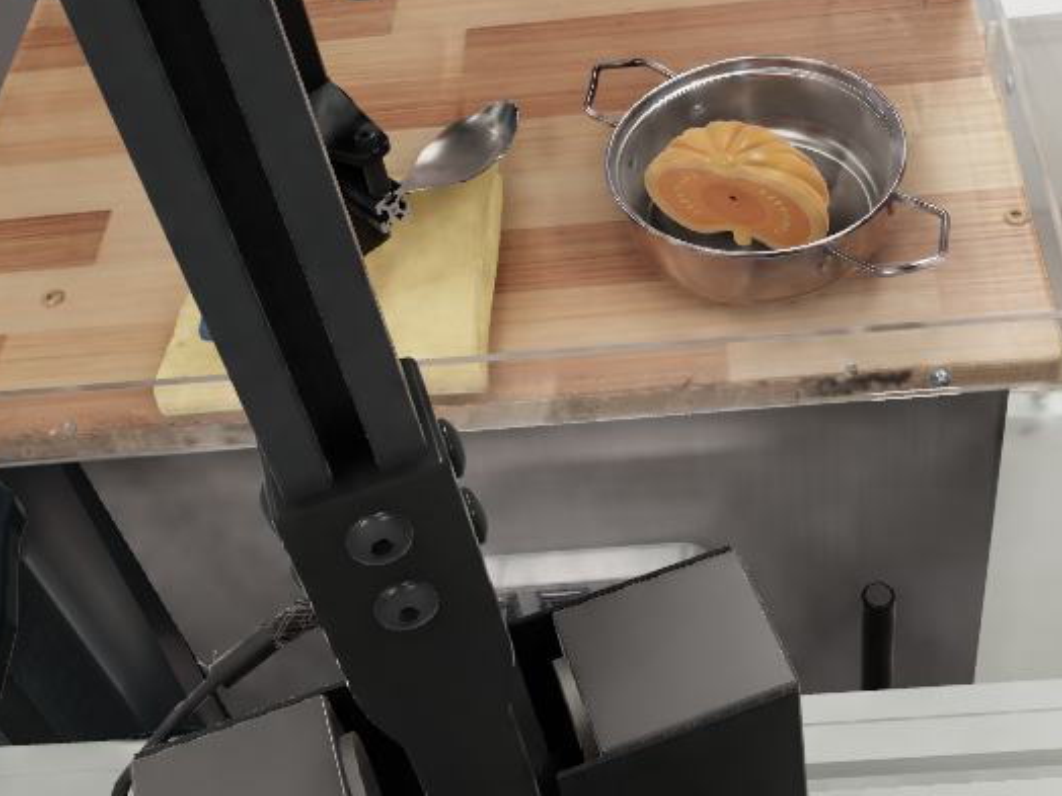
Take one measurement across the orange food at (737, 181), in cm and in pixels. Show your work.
Physical size ≈ 5.6 cm
Edges: (657, 157), (826, 208)
Size in pixels = √((826 - 657)² + (208 - 157)²) = 177 px
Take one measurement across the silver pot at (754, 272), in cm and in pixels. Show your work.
Physical size ≈ 9.5 cm
Edges: (608, 184), (903, 174)
Size in pixels = √((903 - 608)² + (184 - 174)²) = 295 px
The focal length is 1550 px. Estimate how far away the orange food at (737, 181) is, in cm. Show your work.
Distance = focal length · physical size / size in pixels = 1550 · 5.6 / 177 = 49.0 cm
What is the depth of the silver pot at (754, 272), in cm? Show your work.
Distance = focal length · physical size / size in pixels = 1550 · 9.5 / 295 = 49.9 cm
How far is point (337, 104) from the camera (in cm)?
44.8
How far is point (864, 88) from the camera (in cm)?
52.1
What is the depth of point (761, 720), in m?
0.251
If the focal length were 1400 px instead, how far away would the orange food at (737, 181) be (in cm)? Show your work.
Distance = focal length · physical size / size in pixels = 1400 · 5.6 / 177 = 44.3 cm
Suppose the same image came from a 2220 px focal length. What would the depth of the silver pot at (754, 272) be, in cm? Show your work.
Distance = focal length · physical size / size in pixels = 2220 · 9.5 / 295 = 71.5 cm
